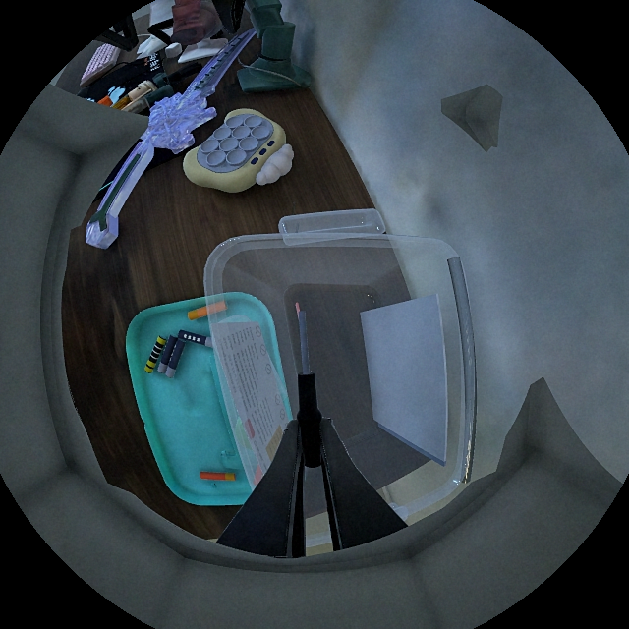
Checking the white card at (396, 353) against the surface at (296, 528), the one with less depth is the surface at (296, 528).
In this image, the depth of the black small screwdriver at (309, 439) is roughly 9.1 centimetres.
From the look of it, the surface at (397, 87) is 15.1 centimetres from the camera.
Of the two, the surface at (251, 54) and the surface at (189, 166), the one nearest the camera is the surface at (189, 166).
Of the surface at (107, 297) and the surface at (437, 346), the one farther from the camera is the surface at (107, 297).
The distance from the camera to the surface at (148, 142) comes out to 19.7 centimetres.
